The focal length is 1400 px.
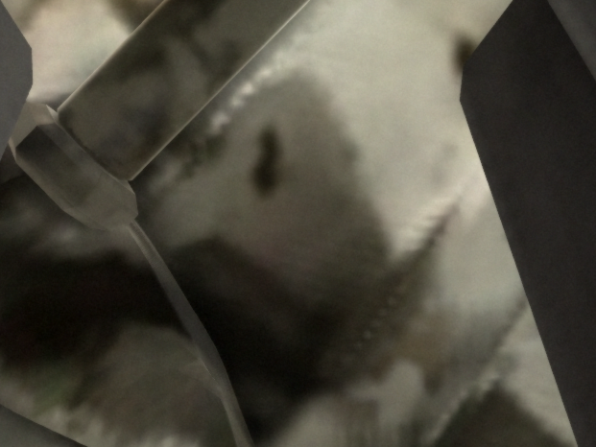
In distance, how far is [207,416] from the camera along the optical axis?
11.7cm

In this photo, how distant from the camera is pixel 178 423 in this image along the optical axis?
0.12 meters

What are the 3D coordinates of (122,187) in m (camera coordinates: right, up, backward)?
(-0.016, 0.003, -0.124)

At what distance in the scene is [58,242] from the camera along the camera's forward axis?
0.12m

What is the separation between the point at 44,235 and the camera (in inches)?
4.94

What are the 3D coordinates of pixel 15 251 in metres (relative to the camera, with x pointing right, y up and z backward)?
(-0.025, -0.003, -0.126)

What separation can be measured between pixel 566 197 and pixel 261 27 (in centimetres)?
4.8

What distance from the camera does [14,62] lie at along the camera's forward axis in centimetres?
10.4

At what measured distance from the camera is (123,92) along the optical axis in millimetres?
122

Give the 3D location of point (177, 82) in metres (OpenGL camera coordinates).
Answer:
(-0.011, 0.012, -0.122)

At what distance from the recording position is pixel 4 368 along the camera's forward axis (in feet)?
0.41

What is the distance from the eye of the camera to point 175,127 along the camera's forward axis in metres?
0.12

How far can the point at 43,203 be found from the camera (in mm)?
126
